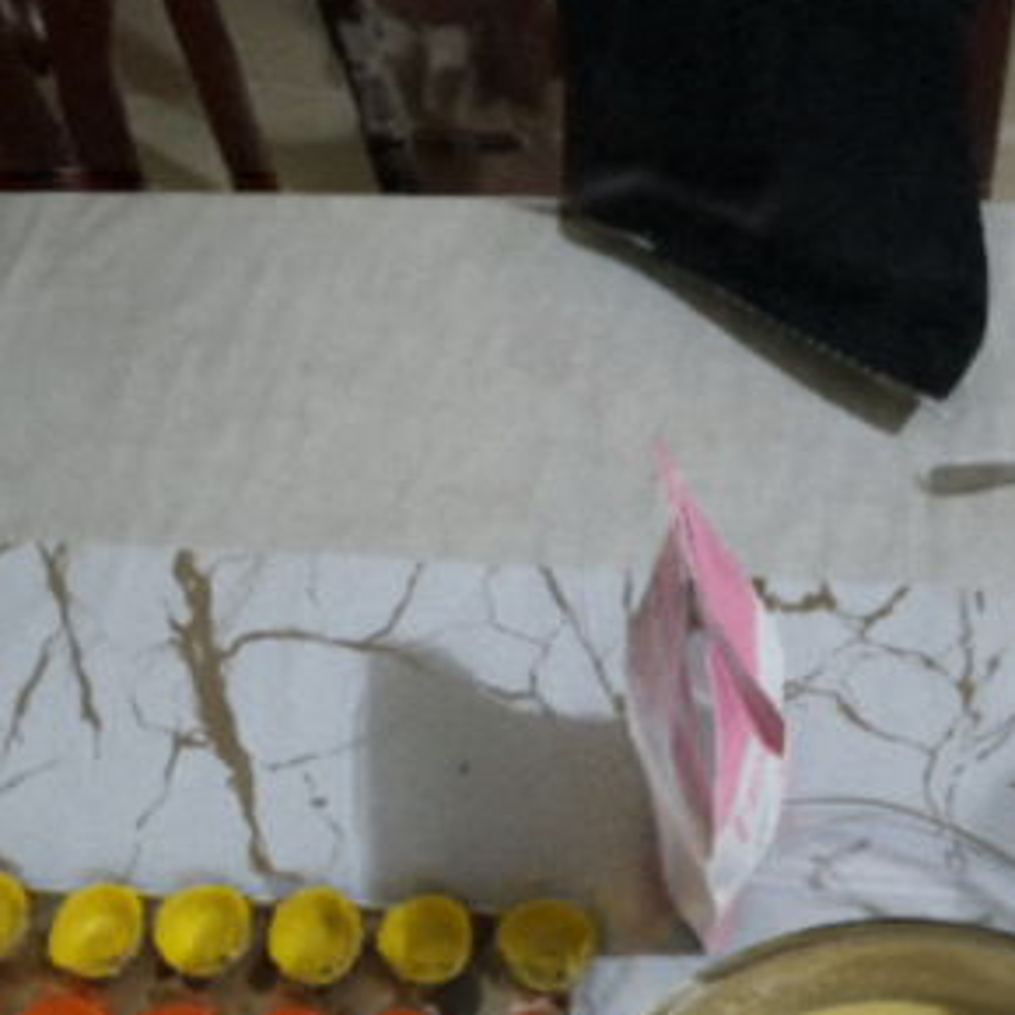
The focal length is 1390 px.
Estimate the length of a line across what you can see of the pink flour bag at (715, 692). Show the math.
Physical span ≈ 6.1 cm
Endpoints: (627, 699), (783, 687)
Apparent span = √((783 - 627)² + (699 - 687)²) = 156 px
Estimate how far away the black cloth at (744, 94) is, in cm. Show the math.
Physical span ≈ 26.5 cm
Endpoints: (564, 77), (969, 116)
Apparent span = √((969 - 564)² + (116 - 77)²) = 407 px
Depth = focal length × physical span / apparent span = 1390 × 26.5 / 407 = 90.5 cm
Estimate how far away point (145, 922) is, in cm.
62.7
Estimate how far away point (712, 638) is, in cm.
46.8
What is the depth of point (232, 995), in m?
0.62
